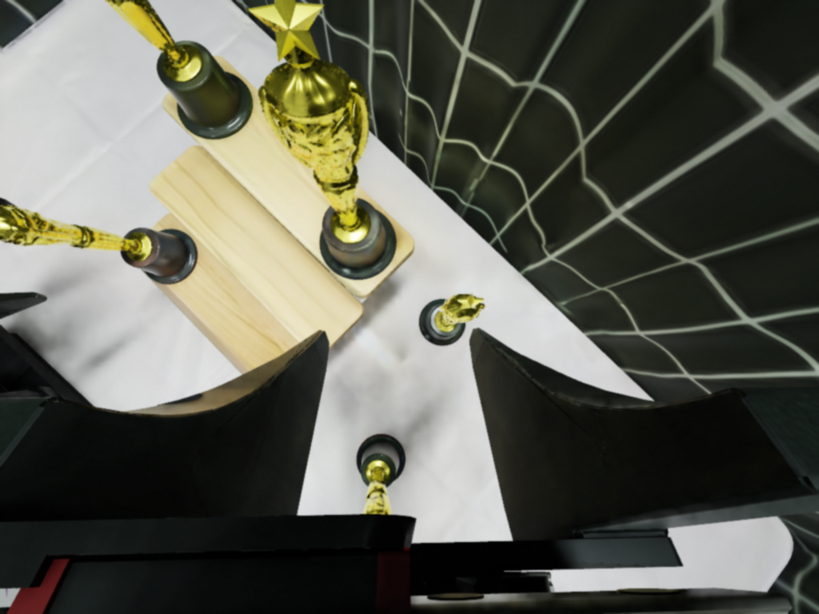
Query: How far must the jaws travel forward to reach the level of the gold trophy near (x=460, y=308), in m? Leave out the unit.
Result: 0.051
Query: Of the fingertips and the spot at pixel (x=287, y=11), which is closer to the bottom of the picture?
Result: The fingertips.
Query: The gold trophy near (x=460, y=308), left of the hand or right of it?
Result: right
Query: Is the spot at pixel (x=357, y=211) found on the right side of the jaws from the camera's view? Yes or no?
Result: No.
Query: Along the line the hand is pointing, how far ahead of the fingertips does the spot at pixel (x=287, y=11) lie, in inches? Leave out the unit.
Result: 0.6
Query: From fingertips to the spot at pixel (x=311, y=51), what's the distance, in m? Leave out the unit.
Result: 0.098
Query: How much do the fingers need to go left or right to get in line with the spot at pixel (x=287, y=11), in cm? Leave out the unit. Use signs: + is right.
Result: -2.2
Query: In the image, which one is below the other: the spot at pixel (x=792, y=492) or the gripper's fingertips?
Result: The spot at pixel (x=792, y=492).
